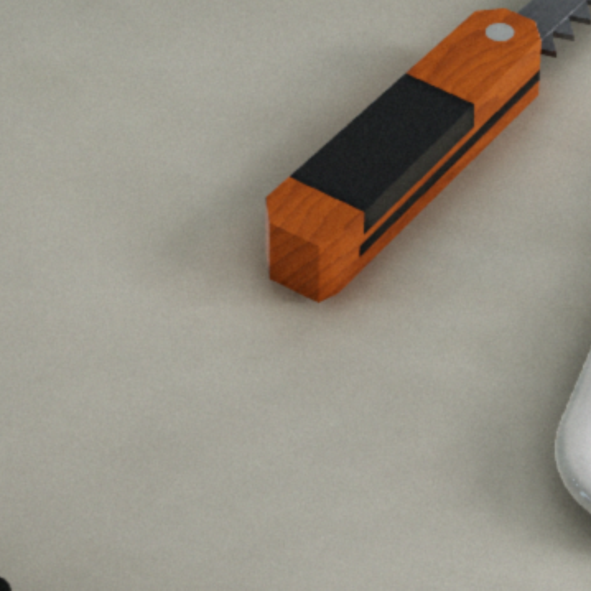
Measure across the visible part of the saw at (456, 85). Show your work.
Physical size ≈ 3.0 cm
Opposite edges: (426, 54), (500, 131)
Size in pixels = √((500 - 426)² + (131 - 54)²) = 107 px
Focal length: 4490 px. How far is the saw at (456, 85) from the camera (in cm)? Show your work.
Distance from the camera = focal length · physical size / size in pixels = 4490 · 3.0 / 107 = 125.9 cm
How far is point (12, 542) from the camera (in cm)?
110.8
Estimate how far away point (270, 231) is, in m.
1.174
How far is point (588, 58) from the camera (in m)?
1.260
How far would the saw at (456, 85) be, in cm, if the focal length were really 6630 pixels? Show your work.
Distance from the camera = focal length · physical size / size in pixels = 6630 · 3.0 / 107 = 185.9 cm
